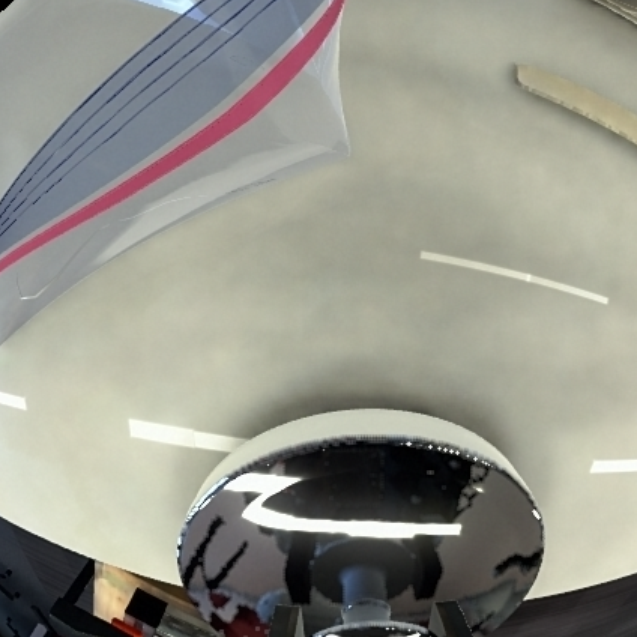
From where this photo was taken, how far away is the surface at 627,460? Roughly 10.3 cm.
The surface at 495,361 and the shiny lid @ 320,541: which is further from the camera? Looks like the surface at 495,361.
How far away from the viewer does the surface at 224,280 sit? Its depth is about 10.3 cm.
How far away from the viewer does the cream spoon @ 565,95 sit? It's 8.2 cm away.
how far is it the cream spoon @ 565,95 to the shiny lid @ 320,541 Around 16.3 cm, point to point.
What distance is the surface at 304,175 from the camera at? Roughly 9.8 cm from the viewpoint.
